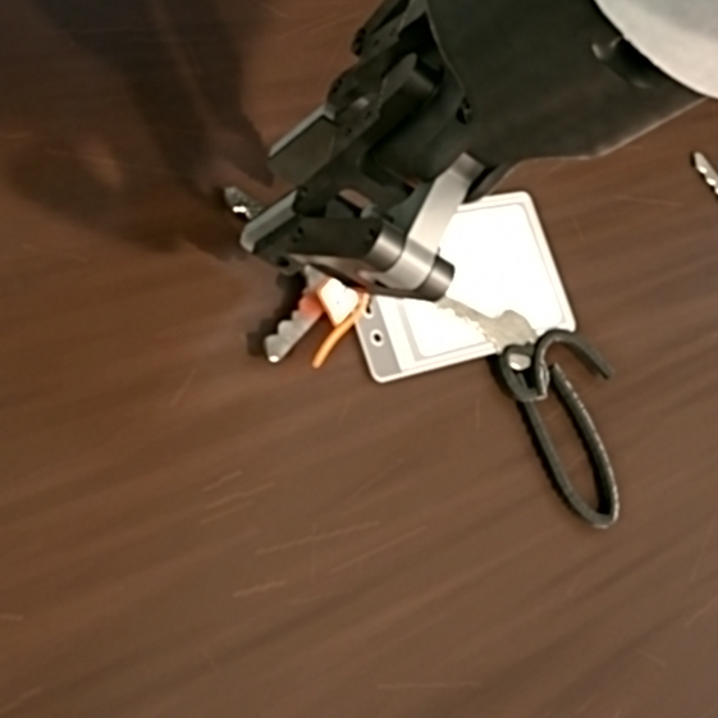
What depth does the camera see pixel (388, 131) at? Reply in plain English. Answer: It's about 0.317 meters away.
Judge whether pixel (343, 538) lies more than 0.6 meters away from the camera. Write 1 for yes and 0 for no. Answer: 0
Please report the distance between the lens and pixel (474, 626). Reply in plain English. Answer: Roughly 0.419 meters from the viewpoint.
What's the camera depth reading for pixel (463, 577)? Reply in plain English. Answer: 0.422 meters, roughly.
I need to know which of pixel (612, 713) and pixel (629, 4) is farther from the camera. Reply in plain English. Answer: Pixel (612, 713).
Say the depth of pixel (717, 3). Reply in plain English. Answer: 0.226 meters, roughly.
What is the direct line distance between pixel (717, 3) and pixel (343, 538)? Reply in plain English. Answer: Approximately 0.227 meters.
